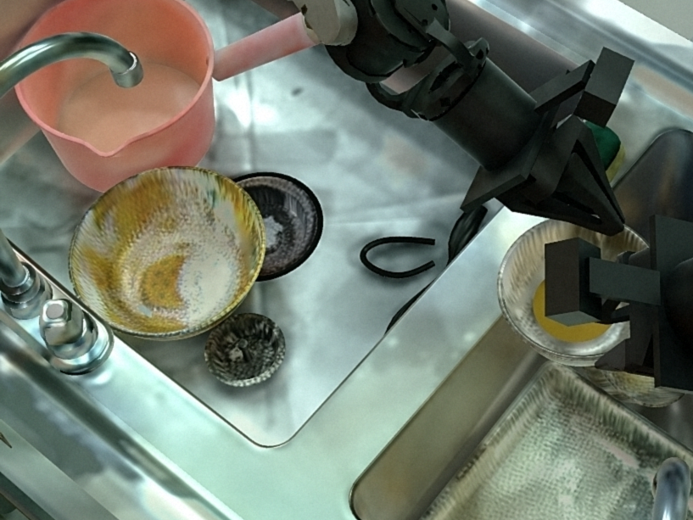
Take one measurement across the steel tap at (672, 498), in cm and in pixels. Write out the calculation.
True span: about 1.8 cm
Edges: (654, 497), (688, 499)
Apparent span = sqrt((688 - 654)^2 + (499 - 497)^2) = 34 px
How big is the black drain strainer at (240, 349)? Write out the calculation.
True span: about 7.1 cm
Edges: (204, 349), (285, 349)
Apparent span = 285 - 204 = 81 px
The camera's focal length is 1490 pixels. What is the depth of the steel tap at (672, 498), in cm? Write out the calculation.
Depth = focal length * true span / apparent span = 1490 * 1.8 / 34 = 78.9 cm
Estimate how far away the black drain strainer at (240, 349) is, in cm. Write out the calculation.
Depth = focal length * true span / apparent span = 1490 * 7.1 / 81 = 130.6 cm
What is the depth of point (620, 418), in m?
1.20
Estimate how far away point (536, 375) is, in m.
1.21
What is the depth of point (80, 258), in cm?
131.5
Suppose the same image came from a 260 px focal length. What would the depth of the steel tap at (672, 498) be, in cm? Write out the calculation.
Depth = focal length * true span / apparent span = 260 * 1.8 / 34 = 13.8 cm
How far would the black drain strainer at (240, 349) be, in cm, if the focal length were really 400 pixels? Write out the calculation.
Depth = focal length * true span / apparent span = 400 * 7.1 / 81 = 35.1 cm
